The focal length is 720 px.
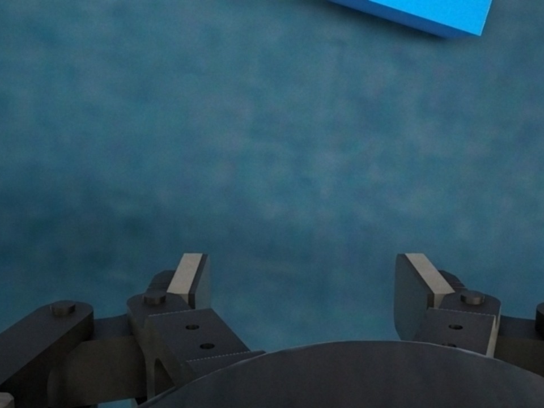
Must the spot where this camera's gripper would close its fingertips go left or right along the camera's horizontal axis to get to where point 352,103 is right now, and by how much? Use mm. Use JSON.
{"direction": "right", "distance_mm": 24}

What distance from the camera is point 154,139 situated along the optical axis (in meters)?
0.296

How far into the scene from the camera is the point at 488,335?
0.404 feet

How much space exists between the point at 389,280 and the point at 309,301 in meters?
0.036

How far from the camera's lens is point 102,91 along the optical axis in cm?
29.1

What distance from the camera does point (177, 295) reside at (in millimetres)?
158

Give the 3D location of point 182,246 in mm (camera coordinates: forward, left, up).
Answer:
(305, 38, -18)

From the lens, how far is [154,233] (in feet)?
0.995

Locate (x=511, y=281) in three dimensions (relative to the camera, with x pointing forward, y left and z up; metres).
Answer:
(0.314, -0.104, -0.034)

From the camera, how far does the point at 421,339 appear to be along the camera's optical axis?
121mm

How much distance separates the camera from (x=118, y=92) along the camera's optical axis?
29.1 centimetres

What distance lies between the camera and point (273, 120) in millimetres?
296

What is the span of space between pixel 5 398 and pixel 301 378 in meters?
0.068

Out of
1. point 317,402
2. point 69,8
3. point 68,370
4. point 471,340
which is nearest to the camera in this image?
point 317,402

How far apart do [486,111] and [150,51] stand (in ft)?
0.459

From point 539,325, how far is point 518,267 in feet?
0.566

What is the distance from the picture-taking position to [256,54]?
29.1 cm

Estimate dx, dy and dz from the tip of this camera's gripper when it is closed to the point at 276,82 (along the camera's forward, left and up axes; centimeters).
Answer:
(9.6, 0.7, 7.4)

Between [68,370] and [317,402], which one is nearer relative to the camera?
[317,402]

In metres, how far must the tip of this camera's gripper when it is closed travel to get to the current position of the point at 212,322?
0.071

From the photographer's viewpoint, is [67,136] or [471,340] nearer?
[471,340]

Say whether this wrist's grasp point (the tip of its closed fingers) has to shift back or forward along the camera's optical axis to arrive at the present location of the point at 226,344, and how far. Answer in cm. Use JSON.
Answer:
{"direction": "back", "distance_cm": 7.8}

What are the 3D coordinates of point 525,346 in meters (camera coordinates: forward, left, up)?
(0.148, -0.052, -0.029)

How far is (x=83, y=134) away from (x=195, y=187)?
5.1 centimetres

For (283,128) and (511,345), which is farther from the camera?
(283,128)

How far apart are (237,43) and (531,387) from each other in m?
0.242

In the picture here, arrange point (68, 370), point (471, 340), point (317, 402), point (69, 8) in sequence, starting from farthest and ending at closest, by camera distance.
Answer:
1. point (69, 8)
2. point (68, 370)
3. point (471, 340)
4. point (317, 402)
